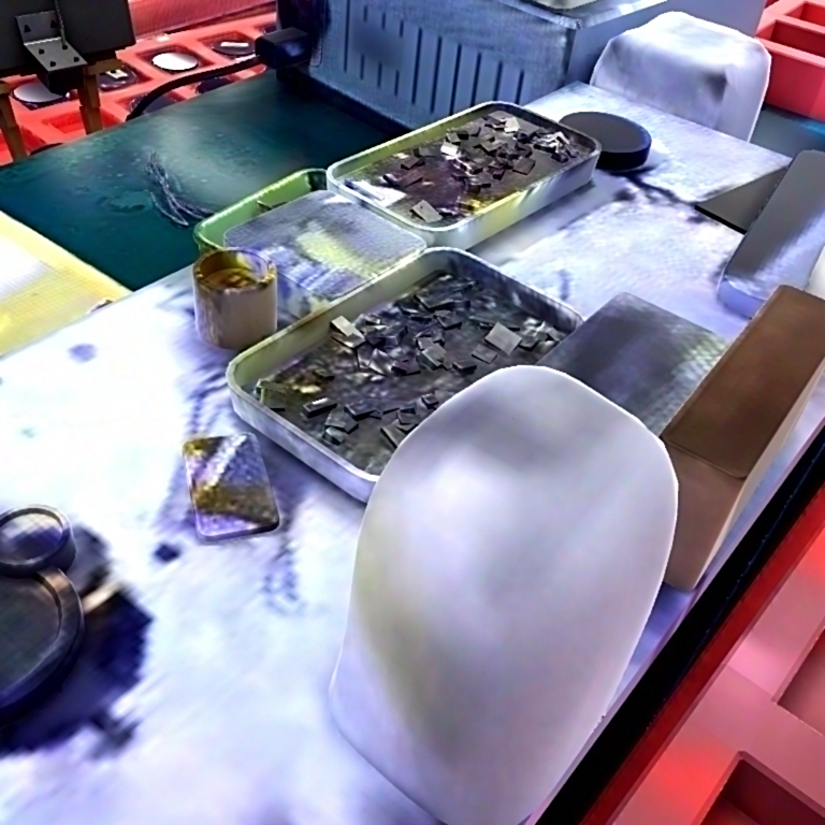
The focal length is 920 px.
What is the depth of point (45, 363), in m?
0.261
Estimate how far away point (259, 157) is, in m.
0.528
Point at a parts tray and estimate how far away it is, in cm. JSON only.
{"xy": [289, 336], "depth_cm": 26.3}
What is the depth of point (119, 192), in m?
0.483
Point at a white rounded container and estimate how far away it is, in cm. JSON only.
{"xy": [492, 632], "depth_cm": 13.7}
